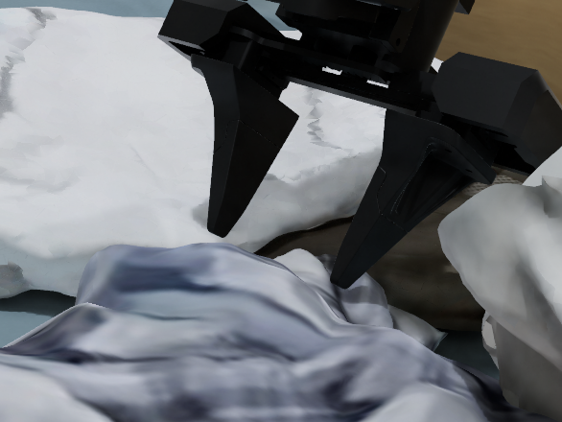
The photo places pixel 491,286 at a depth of 25.9 centimeters.
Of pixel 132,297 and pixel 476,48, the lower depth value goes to pixel 132,297.
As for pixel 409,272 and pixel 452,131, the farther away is pixel 409,272.
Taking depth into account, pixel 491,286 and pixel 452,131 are 11.6 centimeters apart.
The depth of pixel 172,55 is 64.4 centimeters.
